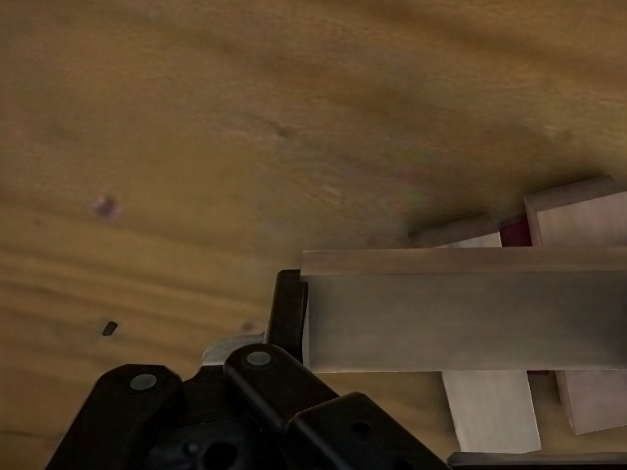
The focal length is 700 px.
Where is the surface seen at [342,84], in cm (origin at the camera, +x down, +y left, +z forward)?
(-4.2, -0.8, 19.3)

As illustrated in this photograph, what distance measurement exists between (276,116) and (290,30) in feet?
0.08

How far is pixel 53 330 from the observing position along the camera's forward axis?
22.6 cm

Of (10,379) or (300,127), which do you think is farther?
(10,379)

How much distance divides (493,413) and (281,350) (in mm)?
117

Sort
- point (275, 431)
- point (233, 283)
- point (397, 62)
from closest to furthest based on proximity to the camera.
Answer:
1. point (275, 431)
2. point (397, 62)
3. point (233, 283)

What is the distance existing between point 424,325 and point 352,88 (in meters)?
0.07

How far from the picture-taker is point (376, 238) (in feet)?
0.69

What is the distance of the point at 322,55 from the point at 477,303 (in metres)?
0.08

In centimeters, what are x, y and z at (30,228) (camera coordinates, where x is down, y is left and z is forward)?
(-0.2, 8.6, 21.3)

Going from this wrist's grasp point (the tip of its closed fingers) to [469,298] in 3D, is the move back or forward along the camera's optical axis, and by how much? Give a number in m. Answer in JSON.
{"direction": "back", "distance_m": 0.019}

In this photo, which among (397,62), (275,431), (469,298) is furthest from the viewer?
(397,62)

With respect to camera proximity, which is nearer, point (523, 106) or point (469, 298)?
point (469, 298)

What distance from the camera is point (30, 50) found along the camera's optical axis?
19.3 centimetres

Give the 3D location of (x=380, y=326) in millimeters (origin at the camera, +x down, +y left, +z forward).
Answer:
(20, -15, 154)

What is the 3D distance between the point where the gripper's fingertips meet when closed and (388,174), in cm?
4.6

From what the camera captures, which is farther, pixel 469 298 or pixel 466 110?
pixel 466 110

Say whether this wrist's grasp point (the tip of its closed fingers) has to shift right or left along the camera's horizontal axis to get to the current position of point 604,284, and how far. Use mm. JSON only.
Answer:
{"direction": "right", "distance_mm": 27}

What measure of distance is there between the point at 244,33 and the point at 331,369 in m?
0.09

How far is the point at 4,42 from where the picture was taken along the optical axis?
0.633 feet

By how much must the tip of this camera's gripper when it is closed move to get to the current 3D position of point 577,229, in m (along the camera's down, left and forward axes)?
(-0.015, -0.036, 0.019)

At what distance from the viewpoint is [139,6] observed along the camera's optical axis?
188 mm

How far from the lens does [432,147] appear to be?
19.9 cm

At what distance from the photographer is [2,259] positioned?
21.7 cm

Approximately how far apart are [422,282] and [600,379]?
0.09 m

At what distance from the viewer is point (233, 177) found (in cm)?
20.4

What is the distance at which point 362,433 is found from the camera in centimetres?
9.1
